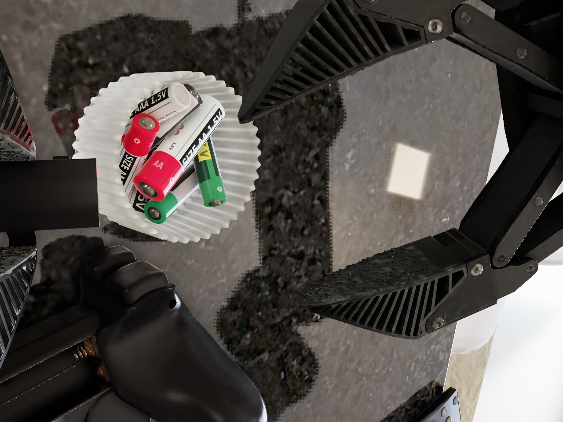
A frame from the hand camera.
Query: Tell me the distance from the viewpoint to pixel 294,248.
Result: 34.6cm
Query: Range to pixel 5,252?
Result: 18.4cm
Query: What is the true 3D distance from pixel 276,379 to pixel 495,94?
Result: 25.7cm
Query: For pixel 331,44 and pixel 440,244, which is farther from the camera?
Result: pixel 440,244
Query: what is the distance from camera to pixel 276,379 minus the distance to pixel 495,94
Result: -10.2cm
